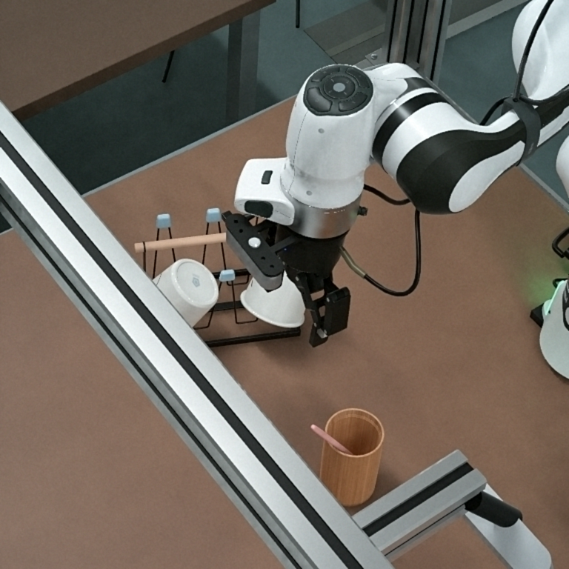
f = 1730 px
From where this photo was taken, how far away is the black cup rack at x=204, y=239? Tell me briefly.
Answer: Somewhere near 2.47 m.
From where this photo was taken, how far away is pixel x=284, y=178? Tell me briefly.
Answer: Somewhere near 1.80 m.
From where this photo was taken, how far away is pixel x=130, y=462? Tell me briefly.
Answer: Somewhere near 2.43 m.
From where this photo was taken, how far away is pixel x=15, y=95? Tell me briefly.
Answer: Somewhere near 2.87 m.
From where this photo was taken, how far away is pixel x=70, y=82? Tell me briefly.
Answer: Somewhere near 2.90 m.
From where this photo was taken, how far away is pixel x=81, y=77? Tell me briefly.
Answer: Somewhere near 2.91 m.
